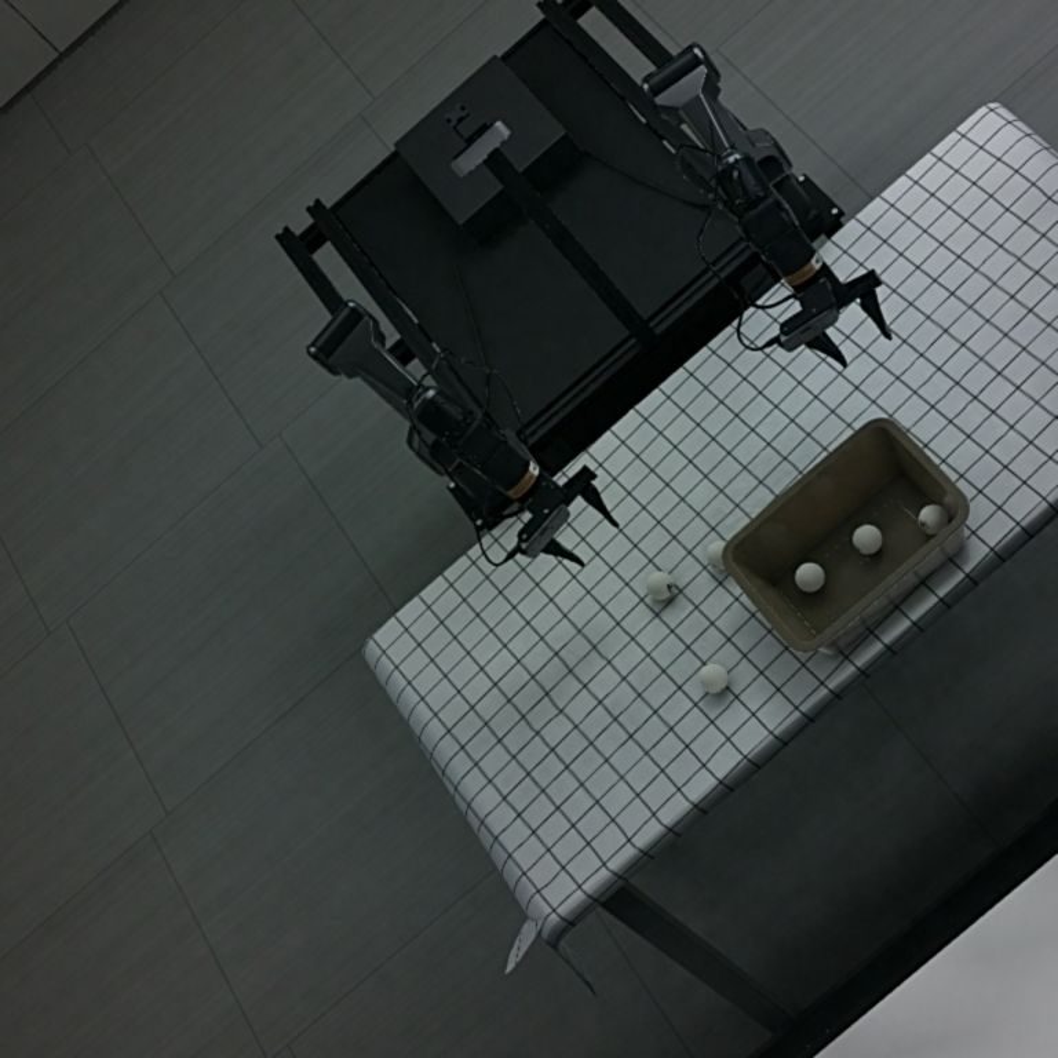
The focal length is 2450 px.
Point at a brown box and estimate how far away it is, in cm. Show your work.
Pixel: (835, 503)
Edge pixels: (761, 613), (937, 464)
Apparent span = √((937 − 761)² + (613 − 464)²) = 231 px
Real span ≈ 30.6 cm
Distance = focal length × real span / apparent span = 2450 × 30.6 / 231 = 324.5 cm
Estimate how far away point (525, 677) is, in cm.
353.1
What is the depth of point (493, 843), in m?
3.428
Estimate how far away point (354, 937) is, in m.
4.407
